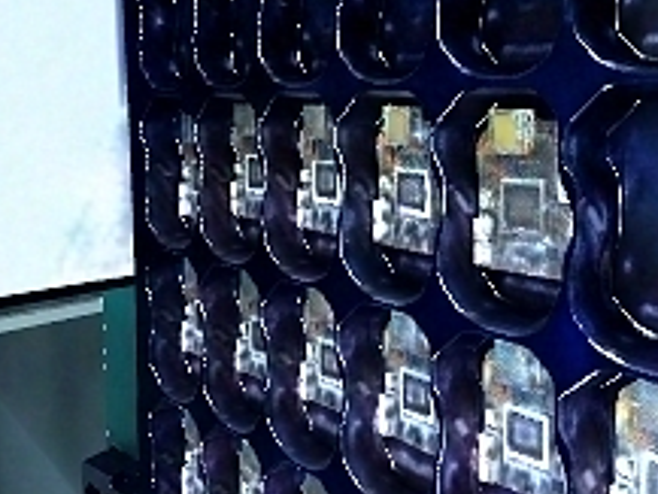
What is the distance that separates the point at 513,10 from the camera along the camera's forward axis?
0.635 feet

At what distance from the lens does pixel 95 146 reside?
52.1cm

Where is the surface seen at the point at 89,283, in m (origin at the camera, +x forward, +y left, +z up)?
(0.535, 0.156, -0.020)

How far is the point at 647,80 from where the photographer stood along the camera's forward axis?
0.14m

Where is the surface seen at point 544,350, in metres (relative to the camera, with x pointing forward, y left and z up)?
(0.185, -0.066, -0.031)

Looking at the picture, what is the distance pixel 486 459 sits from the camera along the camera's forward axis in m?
0.23

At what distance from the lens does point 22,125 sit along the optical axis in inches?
19.51

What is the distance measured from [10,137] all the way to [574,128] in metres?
0.42

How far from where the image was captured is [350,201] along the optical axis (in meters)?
0.25

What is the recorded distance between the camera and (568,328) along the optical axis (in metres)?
0.18

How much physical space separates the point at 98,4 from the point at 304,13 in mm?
278

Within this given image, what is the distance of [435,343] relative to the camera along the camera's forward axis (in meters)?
0.22

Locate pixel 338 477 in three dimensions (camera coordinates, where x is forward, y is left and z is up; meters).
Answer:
(0.278, -0.010, -0.090)

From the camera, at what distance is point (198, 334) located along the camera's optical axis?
0.38 metres
